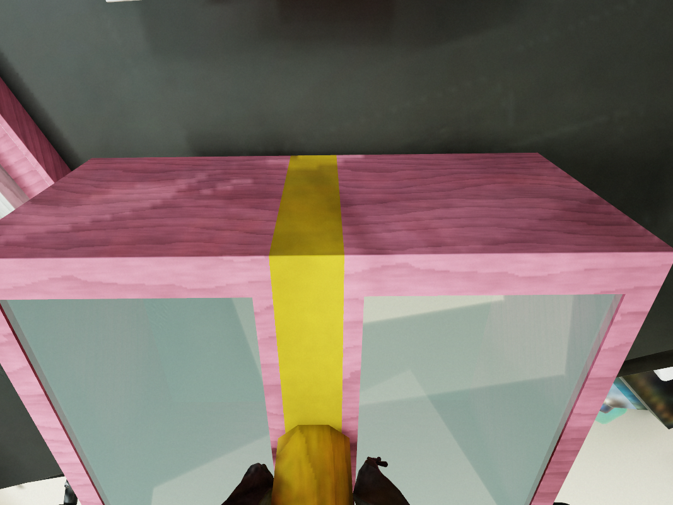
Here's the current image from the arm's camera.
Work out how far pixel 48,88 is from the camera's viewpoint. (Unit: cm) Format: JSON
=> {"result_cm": 14}
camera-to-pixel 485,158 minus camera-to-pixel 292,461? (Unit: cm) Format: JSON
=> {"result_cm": 3}
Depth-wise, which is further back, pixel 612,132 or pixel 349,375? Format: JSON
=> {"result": "pixel 612,132"}
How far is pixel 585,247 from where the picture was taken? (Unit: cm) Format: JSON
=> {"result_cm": 8}
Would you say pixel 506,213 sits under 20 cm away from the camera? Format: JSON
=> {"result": true}
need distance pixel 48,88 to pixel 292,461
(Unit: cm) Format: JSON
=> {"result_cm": 15}
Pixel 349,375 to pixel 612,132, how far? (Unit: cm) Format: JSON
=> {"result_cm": 14}
